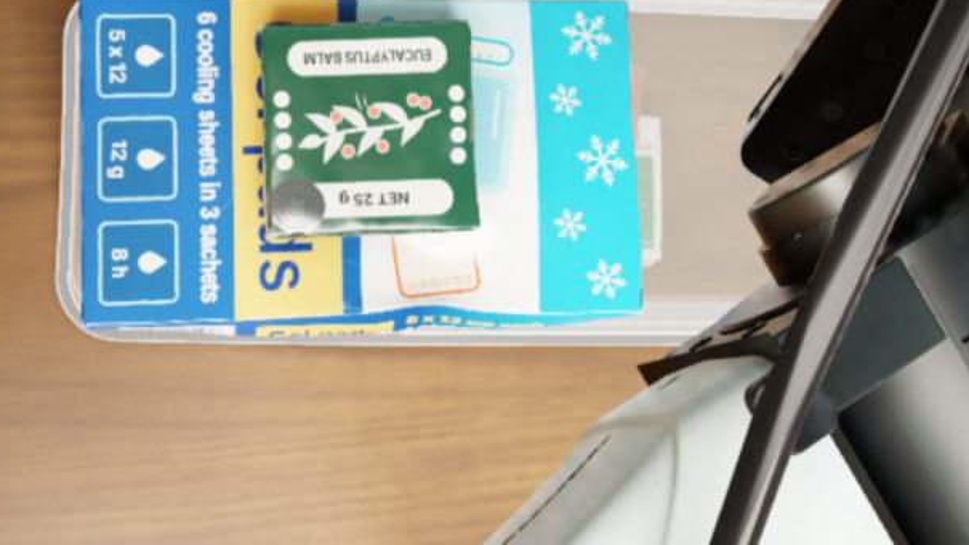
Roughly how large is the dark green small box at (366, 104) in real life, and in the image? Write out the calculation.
Real span ≈ 6.2 cm
Endpoints: (363, 22), (373, 235)
Span in the image = √((373 − 363)² + (235 − 22)²) = 213 px
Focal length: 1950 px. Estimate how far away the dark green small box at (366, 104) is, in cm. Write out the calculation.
Depth = focal length × real span / span in the image = 1950 × 6.2 / 213 = 56.8 cm
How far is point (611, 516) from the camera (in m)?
0.27
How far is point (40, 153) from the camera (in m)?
0.70
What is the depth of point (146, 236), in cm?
58.0
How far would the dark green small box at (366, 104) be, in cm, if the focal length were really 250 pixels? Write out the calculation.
Depth = focal length × real span / span in the image = 250 × 6.2 / 213 = 7.3 cm
